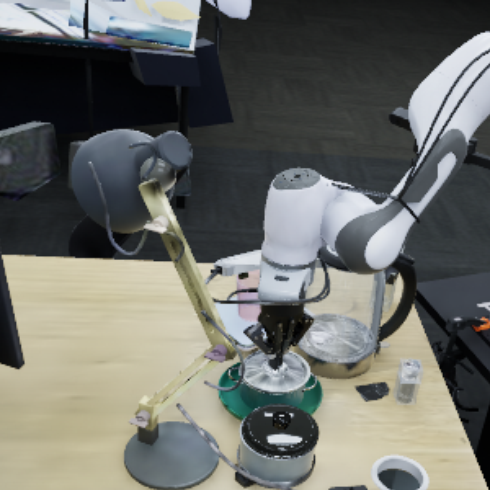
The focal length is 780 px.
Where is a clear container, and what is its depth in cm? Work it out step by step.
Position in the image: (412, 384)
Edges: (402, 405), (413, 359)
Size in pixels = sqrt((413 - 402)**2 + (405 - 359)**2) = 47 px
True size ~ 8.9 cm
Depth = focal length * true size / size in pixels = 780 * 8.9 / 47 = 147.7 cm
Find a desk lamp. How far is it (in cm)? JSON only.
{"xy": [124, 196], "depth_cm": 106.5}
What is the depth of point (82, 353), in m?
1.424
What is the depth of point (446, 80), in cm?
116.7
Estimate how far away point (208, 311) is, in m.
1.064
